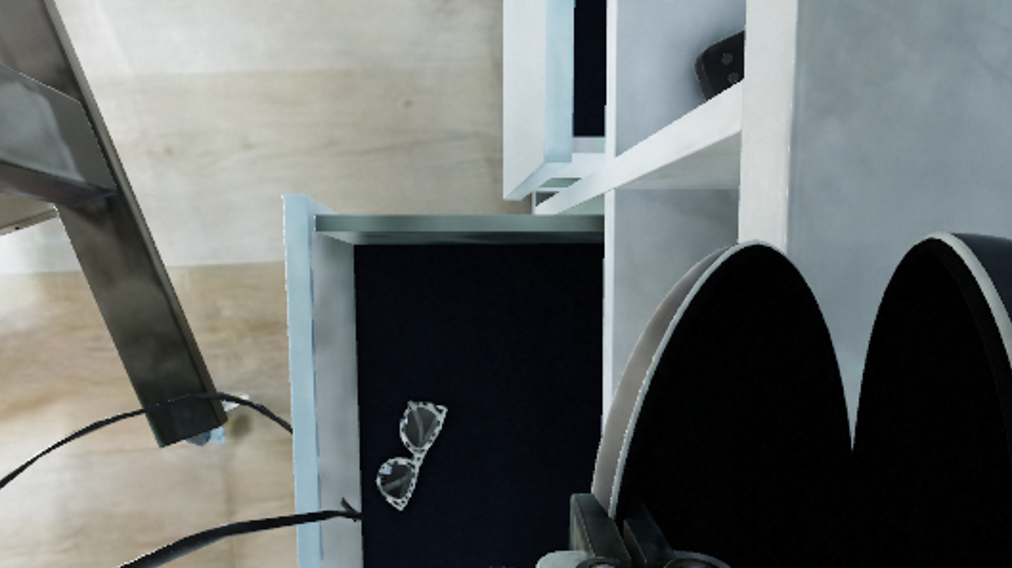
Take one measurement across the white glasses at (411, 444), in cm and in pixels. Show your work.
Real size ≈ 11.5 cm
Opposite edges: (388, 500), (429, 403)
Size in pixels = √((429 − 388)² + (500 − 403)²) = 105 px
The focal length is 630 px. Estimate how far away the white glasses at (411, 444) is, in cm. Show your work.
Distance from the camera = focal length × real size ÷ size in pixels = 630 × 11.5 ÷ 105 = 69.0 cm
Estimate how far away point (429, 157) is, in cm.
79.1
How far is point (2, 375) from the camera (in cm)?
77.8
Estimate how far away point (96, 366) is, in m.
0.786
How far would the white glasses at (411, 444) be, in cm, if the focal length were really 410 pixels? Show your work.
Distance from the camera = focal length × real size ÷ size in pixels = 410 × 11.5 ÷ 105 = 44.9 cm
